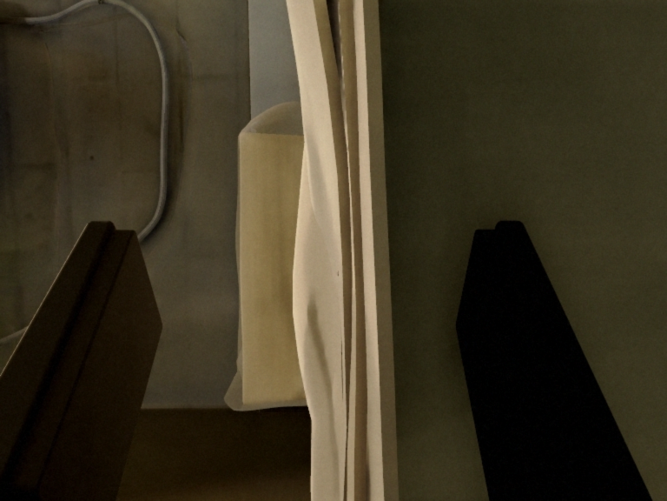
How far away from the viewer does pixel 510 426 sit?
0.236ft

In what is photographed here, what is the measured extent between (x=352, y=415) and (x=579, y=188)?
0.086 m

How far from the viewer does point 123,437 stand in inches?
3.34

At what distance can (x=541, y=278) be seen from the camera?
81mm

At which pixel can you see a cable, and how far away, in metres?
(136, 13), 0.674 metres

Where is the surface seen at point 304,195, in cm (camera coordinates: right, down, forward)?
(-0.5, -1.0, 11.2)

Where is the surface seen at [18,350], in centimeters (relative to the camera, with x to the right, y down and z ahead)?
(-3.7, 1.2, 7.2)

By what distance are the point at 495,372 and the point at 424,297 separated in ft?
0.159

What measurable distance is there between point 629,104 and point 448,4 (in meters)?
0.042

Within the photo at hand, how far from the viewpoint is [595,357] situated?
0.128 metres

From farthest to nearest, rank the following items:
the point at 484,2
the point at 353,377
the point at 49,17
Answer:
the point at 49,17, the point at 484,2, the point at 353,377

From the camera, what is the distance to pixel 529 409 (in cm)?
6.7

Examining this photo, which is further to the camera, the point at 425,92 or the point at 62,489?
the point at 425,92

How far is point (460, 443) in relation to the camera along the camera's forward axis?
0.130 meters

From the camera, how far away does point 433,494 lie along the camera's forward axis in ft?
0.429

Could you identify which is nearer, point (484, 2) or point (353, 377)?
point (353, 377)

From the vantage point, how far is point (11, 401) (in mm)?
67

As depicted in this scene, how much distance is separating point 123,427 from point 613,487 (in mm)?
62
